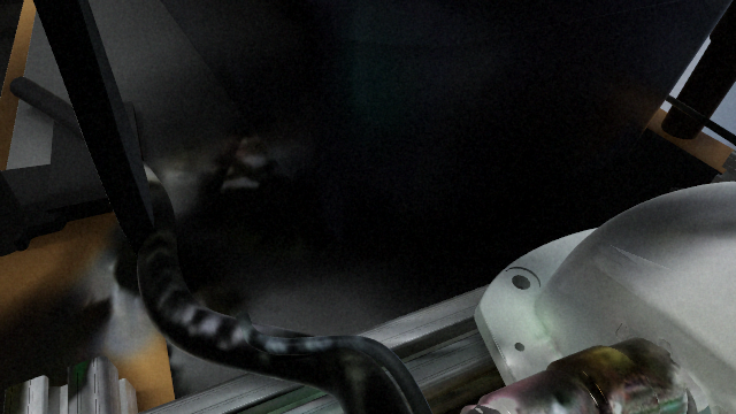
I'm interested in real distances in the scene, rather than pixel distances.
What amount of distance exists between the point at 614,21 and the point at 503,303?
164 millimetres

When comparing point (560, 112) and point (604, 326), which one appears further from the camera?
point (560, 112)

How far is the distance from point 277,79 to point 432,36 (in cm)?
11.9

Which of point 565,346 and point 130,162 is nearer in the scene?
point 565,346

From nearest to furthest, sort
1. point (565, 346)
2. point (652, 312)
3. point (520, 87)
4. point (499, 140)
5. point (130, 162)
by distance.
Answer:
point (652, 312) < point (565, 346) < point (130, 162) < point (520, 87) < point (499, 140)

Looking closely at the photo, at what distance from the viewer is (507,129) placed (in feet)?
0.863

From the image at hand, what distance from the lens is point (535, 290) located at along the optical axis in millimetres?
212

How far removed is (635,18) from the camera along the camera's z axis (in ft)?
0.830

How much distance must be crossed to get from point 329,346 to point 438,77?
0.124m

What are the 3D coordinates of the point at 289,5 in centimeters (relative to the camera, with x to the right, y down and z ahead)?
(-3.3, -8.5, 19.3)

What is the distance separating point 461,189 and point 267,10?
0.150m

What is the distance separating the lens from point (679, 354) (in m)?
0.128

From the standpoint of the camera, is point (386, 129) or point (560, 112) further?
point (560, 112)

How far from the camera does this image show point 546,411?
0.120 m

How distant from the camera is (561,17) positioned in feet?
0.688

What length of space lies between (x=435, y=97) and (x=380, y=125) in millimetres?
29

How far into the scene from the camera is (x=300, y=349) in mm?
161

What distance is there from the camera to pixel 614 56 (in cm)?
26.9

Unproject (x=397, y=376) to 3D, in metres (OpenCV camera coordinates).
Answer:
(0.010, 0.058, 0.158)

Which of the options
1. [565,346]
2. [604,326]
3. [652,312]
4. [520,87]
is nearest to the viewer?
[652,312]

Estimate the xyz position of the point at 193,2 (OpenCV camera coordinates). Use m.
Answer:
(-0.156, -0.183, 0.411)

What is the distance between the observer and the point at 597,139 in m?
0.336

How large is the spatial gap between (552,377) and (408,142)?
0.433 feet
